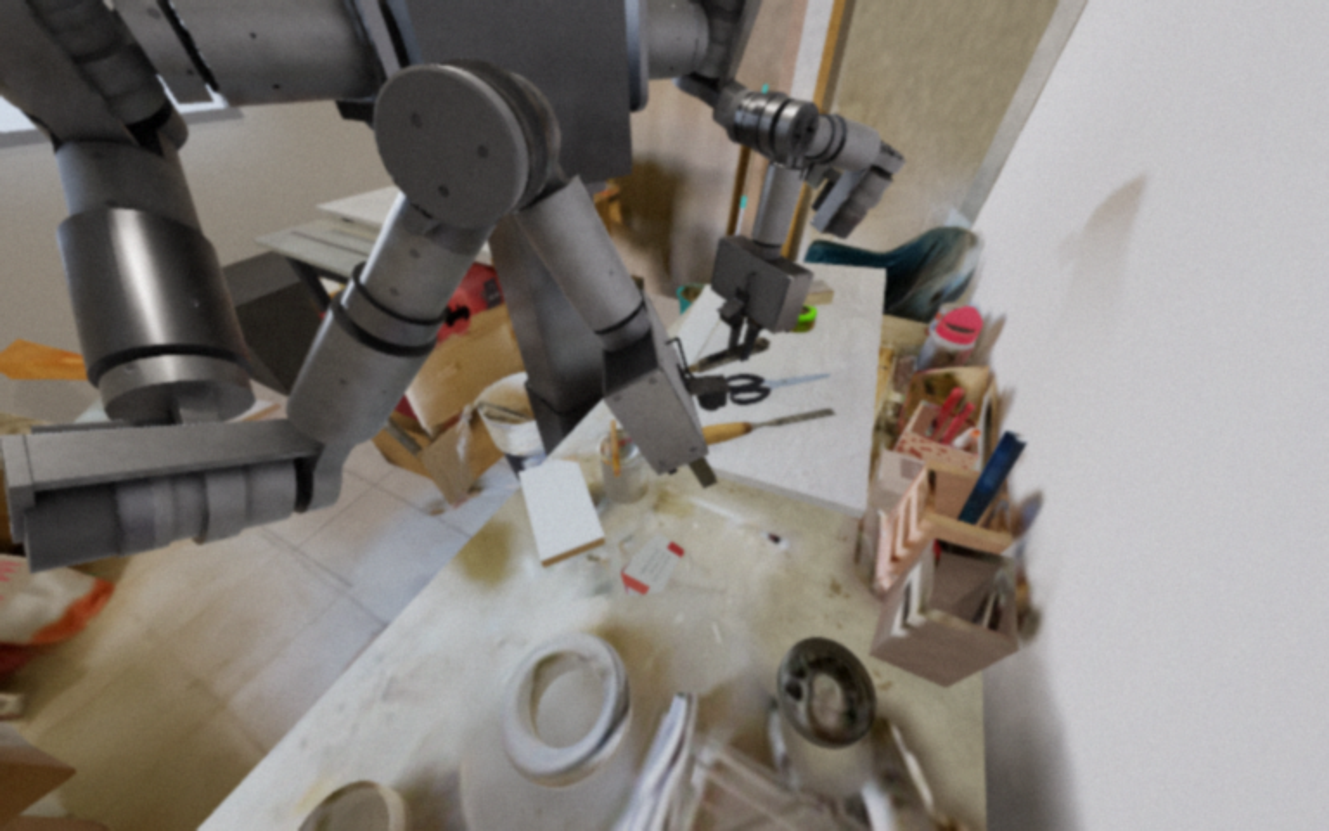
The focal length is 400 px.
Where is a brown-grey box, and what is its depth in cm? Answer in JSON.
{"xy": [918, 632], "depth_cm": 38.4}
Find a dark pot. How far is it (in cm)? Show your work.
Position in the image: (819, 672)
Opposite edges: (792, 727), (859, 660)
Apparent span = √((859 − 792)² + (727 − 660)²) = 95 px
Physical span ≈ 9.3 cm
Distance = focal length × physical span / apparent span = 400 × 9.3 / 95 = 39.2 cm
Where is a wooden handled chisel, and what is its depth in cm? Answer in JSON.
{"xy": [727, 431], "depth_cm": 59.5}
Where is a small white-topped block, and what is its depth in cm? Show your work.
Position in the image: (547, 485)
Opposite edges: (529, 520), (591, 499)
Apparent span = √((591 − 529)² + (520 − 499)²) = 65 px
Physical span ≈ 8.7 cm
Distance = focal length × physical span / apparent span = 400 × 8.7 / 65 = 53.5 cm
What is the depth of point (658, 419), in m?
0.276
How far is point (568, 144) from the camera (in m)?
0.550
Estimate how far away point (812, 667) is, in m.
0.392
